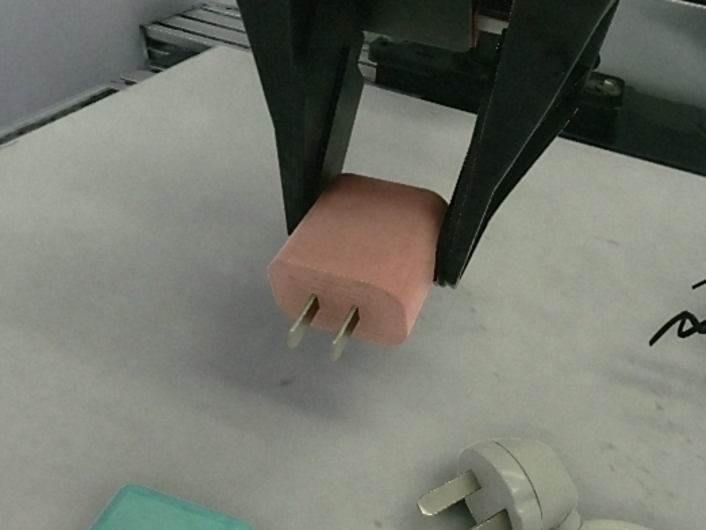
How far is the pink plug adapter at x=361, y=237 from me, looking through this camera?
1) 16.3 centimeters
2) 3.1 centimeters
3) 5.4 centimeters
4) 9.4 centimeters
1
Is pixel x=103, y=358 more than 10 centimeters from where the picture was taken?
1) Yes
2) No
1
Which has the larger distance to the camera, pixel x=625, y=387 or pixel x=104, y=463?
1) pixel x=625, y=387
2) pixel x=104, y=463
1
